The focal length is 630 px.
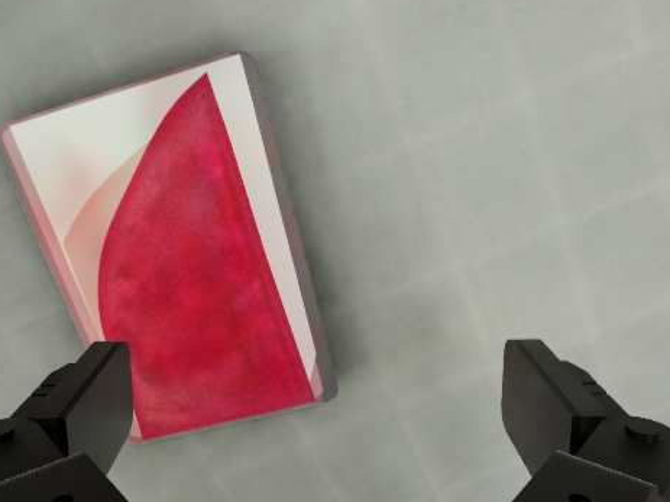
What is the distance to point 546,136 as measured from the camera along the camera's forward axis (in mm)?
211

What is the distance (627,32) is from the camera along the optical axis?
0.200 m

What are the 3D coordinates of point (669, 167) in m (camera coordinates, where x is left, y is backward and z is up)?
(-0.115, -0.221, 0.029)

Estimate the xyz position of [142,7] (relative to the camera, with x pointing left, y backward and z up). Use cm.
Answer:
(5.7, -18.1, 7.2)

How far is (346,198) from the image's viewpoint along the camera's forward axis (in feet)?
0.698

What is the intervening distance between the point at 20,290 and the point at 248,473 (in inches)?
4.46

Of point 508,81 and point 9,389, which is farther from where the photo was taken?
point 9,389

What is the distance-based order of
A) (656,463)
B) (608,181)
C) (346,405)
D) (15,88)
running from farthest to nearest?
1. (346,405)
2. (608,181)
3. (15,88)
4. (656,463)

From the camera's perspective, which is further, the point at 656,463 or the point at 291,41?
the point at 291,41

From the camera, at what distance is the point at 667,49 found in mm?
204

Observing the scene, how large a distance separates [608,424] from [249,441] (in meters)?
0.170

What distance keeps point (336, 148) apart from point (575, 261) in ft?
0.319

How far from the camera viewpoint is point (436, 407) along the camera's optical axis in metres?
0.252

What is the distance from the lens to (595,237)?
22.9 centimetres

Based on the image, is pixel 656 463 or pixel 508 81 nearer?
pixel 656 463

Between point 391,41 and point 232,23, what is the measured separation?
4.9cm

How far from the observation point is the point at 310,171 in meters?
0.207

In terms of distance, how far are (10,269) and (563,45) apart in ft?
0.645

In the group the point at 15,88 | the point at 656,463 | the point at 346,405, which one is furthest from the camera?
the point at 346,405

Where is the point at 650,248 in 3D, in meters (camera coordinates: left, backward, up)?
(-0.113, -0.233, 0.001)

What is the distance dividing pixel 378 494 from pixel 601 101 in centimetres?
17.4

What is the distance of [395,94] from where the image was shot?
0.200 m

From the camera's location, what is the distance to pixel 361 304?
230 mm
